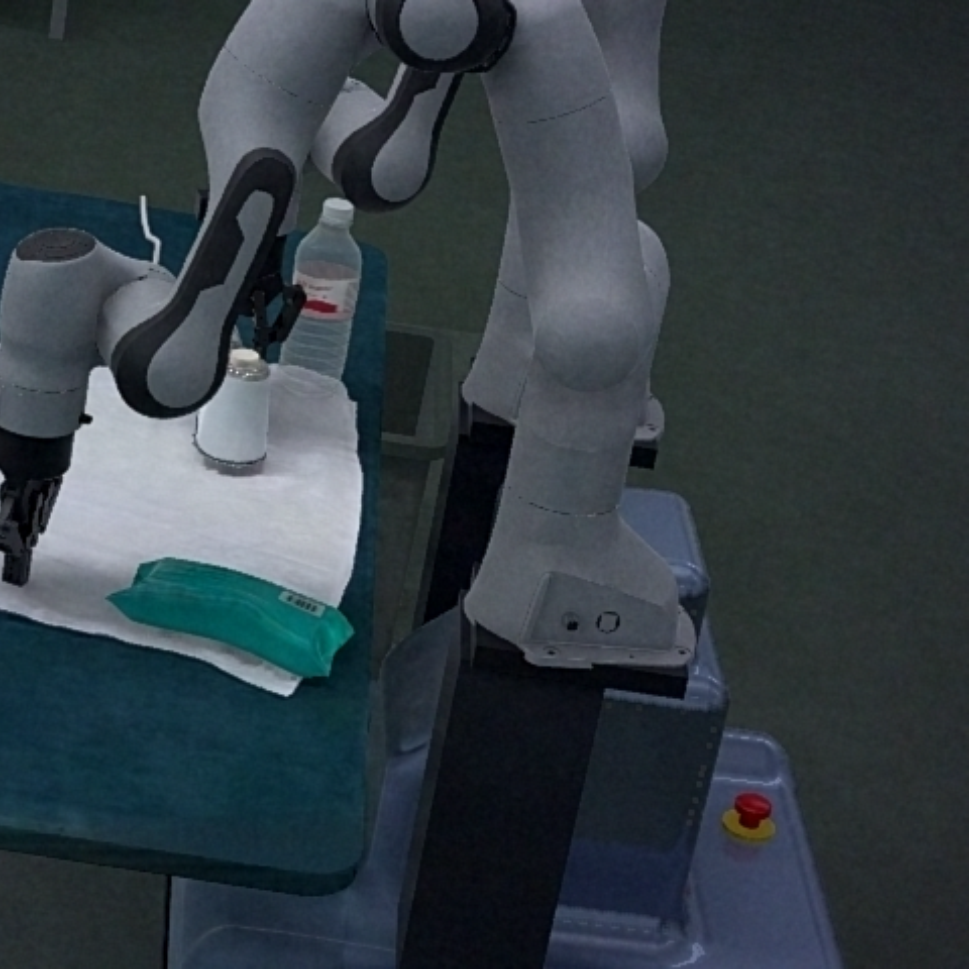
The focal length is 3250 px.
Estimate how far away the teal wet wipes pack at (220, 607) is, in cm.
319.0
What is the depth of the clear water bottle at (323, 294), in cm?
363.1
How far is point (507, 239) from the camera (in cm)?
347.4
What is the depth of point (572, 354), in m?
2.86
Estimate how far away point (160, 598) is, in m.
2.98
